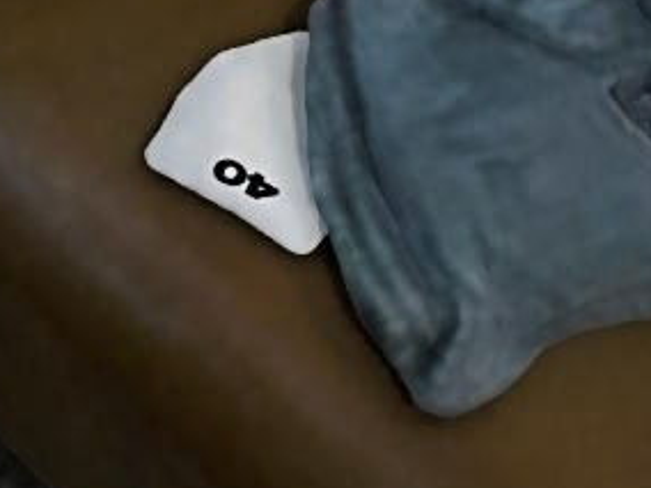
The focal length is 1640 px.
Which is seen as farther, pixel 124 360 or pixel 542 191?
pixel 124 360

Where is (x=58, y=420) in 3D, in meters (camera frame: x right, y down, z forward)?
(-0.130, 0.086, 0.795)

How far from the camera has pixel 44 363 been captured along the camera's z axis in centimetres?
73.9

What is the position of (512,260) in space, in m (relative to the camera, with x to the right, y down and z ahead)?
(0.069, 0.006, 0.614)

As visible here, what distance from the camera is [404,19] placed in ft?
2.117

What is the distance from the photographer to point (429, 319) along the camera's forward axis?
618 mm

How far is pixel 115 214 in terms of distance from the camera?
65.7 centimetres

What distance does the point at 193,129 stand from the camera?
65.8 centimetres

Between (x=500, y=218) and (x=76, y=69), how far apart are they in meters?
0.197

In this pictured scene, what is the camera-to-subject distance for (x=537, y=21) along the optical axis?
0.634 m

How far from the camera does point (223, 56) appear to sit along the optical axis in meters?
0.681

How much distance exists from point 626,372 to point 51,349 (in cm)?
24.6

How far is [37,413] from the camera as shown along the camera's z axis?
819mm

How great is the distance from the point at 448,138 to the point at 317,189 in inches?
2.29

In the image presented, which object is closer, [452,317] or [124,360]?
[452,317]

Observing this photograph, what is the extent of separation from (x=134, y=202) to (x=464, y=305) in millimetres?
141
